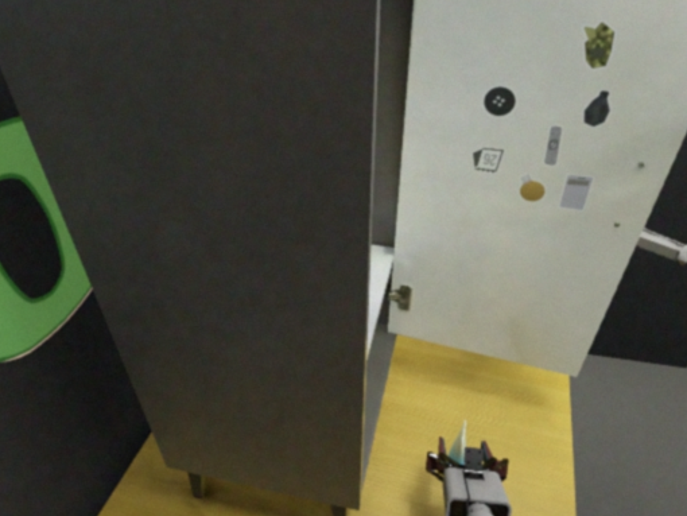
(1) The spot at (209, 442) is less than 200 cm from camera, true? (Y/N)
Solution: Y
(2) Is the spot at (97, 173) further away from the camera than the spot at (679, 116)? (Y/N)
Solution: N
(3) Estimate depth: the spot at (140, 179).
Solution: 49.3 cm
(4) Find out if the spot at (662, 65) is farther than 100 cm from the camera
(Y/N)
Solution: N
